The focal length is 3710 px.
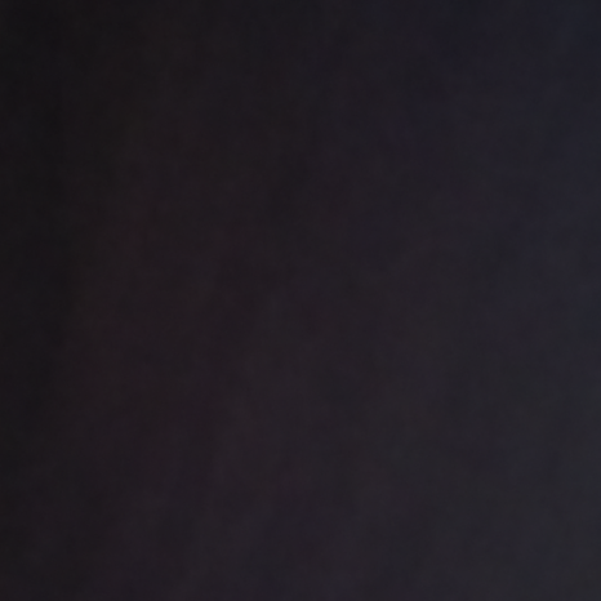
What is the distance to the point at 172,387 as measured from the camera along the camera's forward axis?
0.330m

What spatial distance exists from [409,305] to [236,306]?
16 millimetres

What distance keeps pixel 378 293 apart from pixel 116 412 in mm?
28

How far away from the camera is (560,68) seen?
314 millimetres

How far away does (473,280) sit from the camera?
0.320 meters

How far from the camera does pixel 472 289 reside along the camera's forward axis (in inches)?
12.62

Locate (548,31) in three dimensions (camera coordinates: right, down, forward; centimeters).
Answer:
(2.1, -2.3, 31.3)

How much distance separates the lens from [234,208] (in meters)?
0.323

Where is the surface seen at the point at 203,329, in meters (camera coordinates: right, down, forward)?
(-0.009, 0.003, 0.327)

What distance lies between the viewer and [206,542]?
33.2 cm

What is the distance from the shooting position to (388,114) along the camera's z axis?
1.038ft

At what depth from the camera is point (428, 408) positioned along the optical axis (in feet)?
1.064

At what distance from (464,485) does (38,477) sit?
4.1 centimetres

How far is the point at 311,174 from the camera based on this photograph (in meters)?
0.320

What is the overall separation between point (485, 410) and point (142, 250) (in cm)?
3.4

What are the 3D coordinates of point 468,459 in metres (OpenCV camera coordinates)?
(0.015, 0.014, 0.326)
